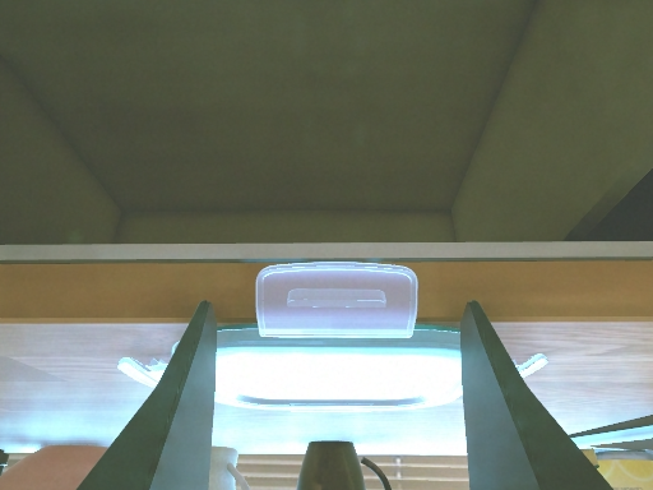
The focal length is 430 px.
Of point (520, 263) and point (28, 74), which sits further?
point (28, 74)

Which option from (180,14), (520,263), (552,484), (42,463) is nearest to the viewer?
(552,484)

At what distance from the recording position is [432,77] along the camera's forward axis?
0.288 metres

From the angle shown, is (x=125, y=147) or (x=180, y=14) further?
(x=125, y=147)

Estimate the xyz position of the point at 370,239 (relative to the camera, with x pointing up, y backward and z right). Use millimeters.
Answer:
(5, -408, 42)

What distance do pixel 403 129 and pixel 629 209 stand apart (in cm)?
16.5

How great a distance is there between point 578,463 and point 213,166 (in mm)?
337

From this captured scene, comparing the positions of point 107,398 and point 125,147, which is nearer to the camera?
point 107,398

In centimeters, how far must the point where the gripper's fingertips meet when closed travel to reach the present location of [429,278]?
4.1

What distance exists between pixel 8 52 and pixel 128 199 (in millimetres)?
160

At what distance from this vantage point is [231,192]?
400mm

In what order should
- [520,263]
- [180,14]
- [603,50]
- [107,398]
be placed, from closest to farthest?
[520,263]
[603,50]
[180,14]
[107,398]

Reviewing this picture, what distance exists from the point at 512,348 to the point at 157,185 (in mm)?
332

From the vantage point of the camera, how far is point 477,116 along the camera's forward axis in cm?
31.8

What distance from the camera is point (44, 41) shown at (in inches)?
10.47

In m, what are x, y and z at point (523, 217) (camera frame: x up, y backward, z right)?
(0.017, -0.261, 0.120)

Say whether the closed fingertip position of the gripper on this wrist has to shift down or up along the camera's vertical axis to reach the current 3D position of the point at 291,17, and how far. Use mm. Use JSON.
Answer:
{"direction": "up", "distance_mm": 154}

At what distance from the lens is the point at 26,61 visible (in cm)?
27.9

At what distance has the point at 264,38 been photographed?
26.4cm

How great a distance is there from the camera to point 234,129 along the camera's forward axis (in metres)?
0.331

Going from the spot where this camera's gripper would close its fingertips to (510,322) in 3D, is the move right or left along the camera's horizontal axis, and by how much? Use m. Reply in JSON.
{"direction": "right", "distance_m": 0.059}

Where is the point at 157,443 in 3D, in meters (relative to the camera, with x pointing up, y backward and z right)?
(-0.043, -0.092, -0.037)

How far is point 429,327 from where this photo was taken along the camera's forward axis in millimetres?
146

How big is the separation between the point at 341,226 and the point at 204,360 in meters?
0.306

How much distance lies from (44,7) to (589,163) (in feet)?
0.999

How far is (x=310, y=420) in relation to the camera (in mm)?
357

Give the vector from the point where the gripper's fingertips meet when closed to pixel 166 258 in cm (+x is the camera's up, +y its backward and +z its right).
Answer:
(1.5, -3.1, -6.3)
